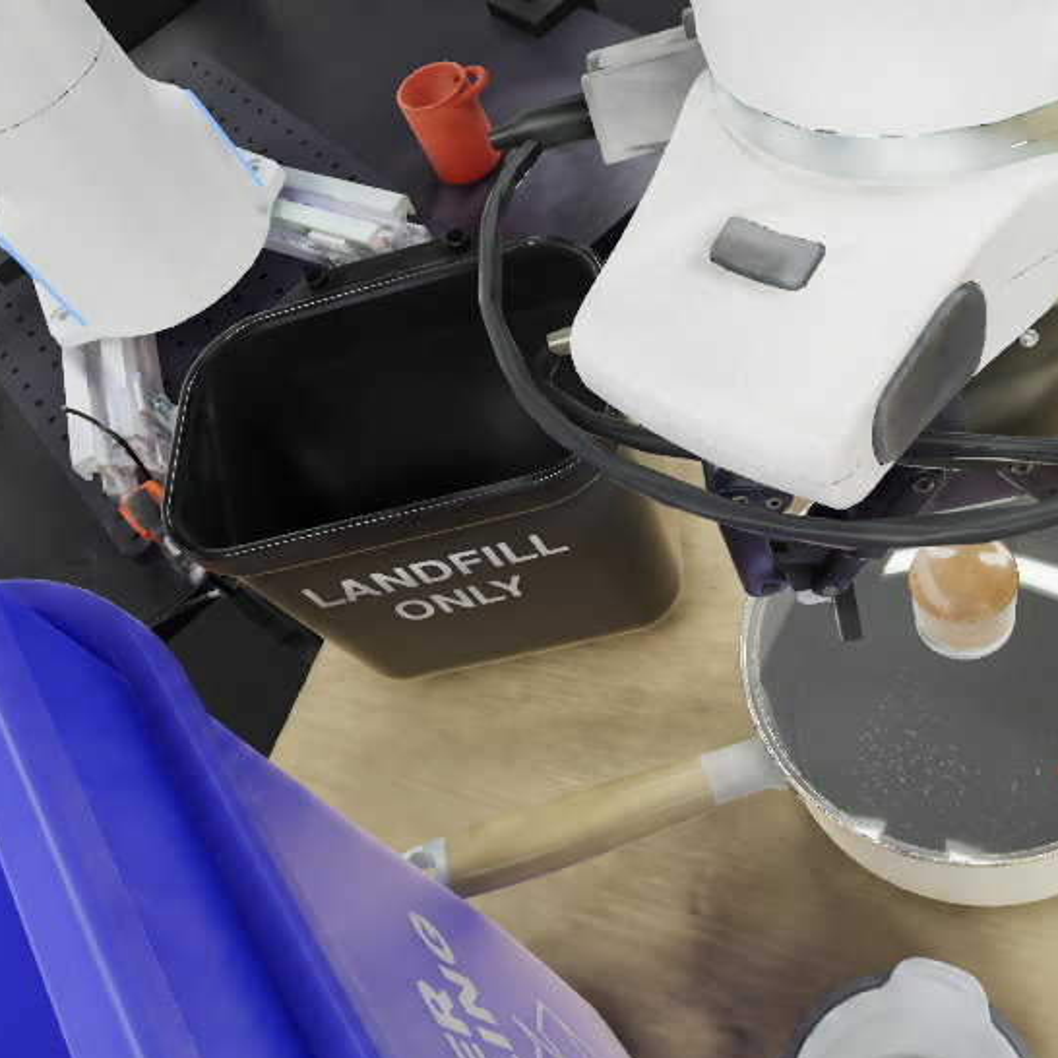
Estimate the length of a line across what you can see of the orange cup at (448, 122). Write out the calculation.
Real span ≈ 5.3 cm
Edge pixels: (413, 128), (486, 117)
Apparent span = √((486 − 413)² + (128 − 117)²) = 74 px
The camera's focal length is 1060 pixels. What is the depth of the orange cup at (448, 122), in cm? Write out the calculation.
Distance from the camera = focal length × real span / apparent span = 1060 × 5.3 / 74 = 75.9 cm
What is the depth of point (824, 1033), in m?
0.347
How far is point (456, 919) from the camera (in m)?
0.296
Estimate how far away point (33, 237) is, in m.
0.630
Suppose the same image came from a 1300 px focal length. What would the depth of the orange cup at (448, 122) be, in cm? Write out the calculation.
Distance from the camera = focal length × real span / apparent span = 1300 × 5.3 / 74 = 93.1 cm
